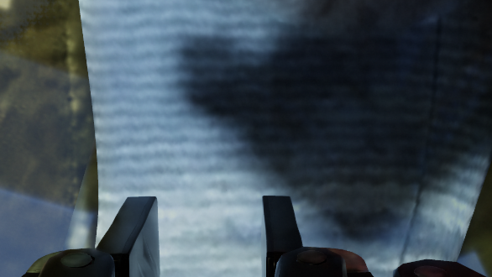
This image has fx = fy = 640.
the spot at [454, 99] left or right of hand ... Right
fingertips to the spot at [153, 133] ... 27 millimeters to the left, 4 millimeters up, 103 millimeters forward
TCP to the spot at [454, 99] along tool axis ... 97 millimeters
the spot at [327, 181] depth along approach from the jaw tips ... 104 millimeters
Wrist-cam up/down from the gripper's centerline toward the spot at [454, 99] ... Up
